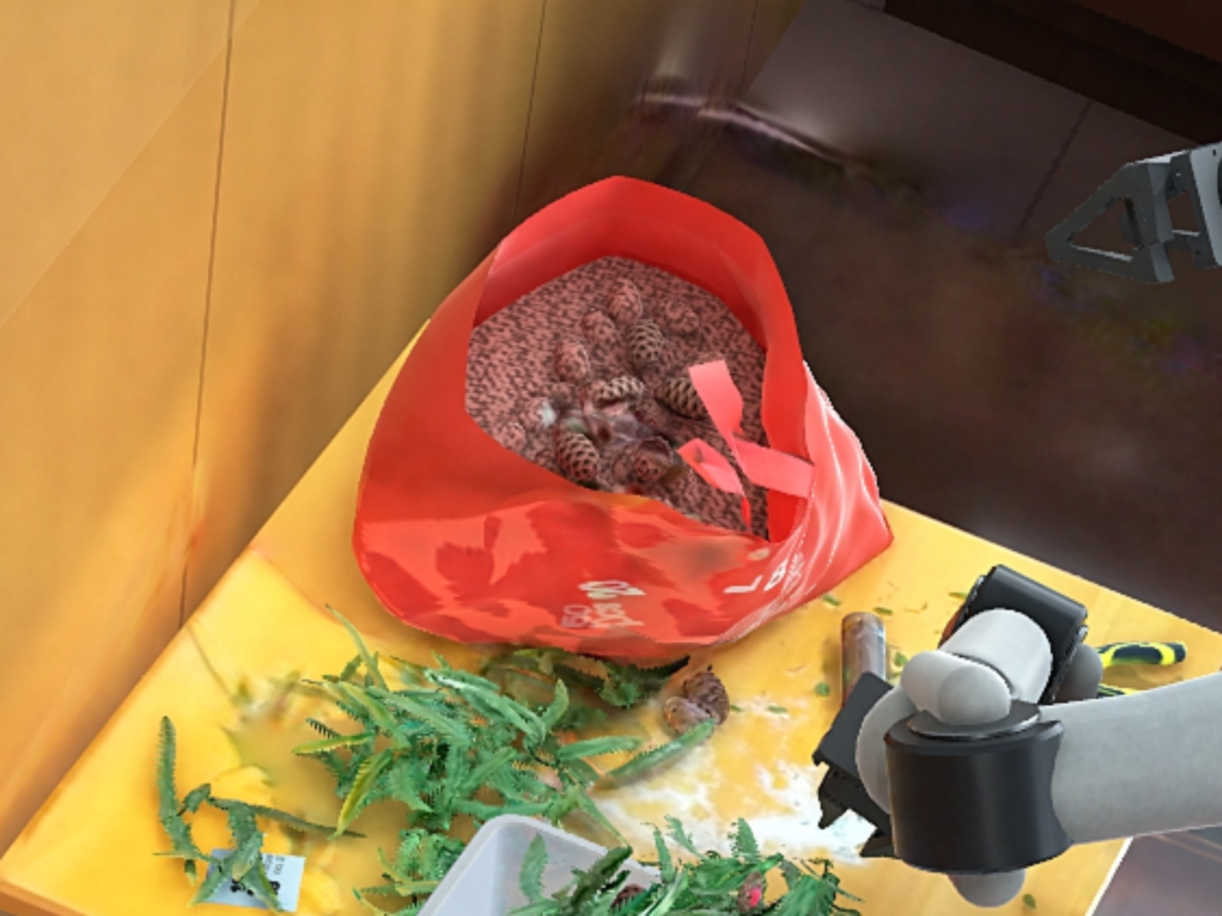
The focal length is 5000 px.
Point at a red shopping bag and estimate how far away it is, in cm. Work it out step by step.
Position in the image: (624, 556)
Edges: (356, 557), (799, 347)
Apparent size = sqrt((799 - 356)^2 + (557 - 347)^2) = 490 px
Actual size: about 31.2 cm
Depth = focal length * actual size / apparent size = 5000 * 31.2 / 490 = 318.4 cm
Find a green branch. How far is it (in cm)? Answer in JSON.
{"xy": [535, 730], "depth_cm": 311.3}
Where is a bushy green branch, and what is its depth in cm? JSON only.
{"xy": [448, 851], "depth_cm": 304.0}
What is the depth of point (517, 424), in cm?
316.8
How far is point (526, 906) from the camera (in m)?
2.816
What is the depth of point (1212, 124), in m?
4.482
